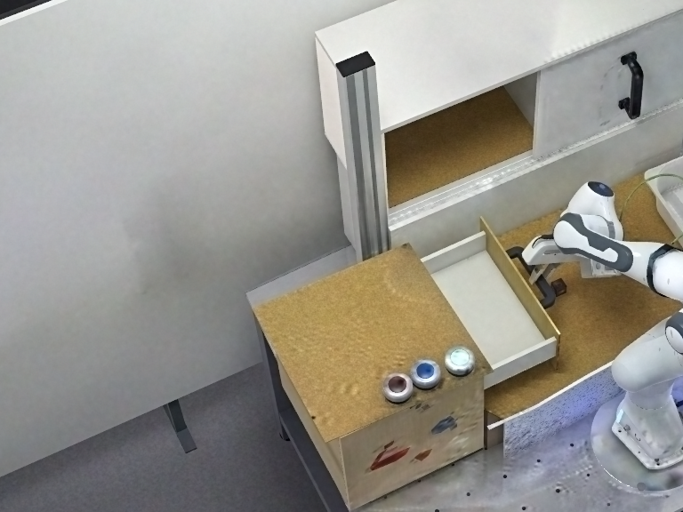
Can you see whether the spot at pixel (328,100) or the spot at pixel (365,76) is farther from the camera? The spot at pixel (328,100)
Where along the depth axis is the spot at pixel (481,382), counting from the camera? ~4.1m
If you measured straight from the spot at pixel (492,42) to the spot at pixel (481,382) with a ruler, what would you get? ~0.8m
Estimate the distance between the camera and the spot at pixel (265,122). ~4.4m
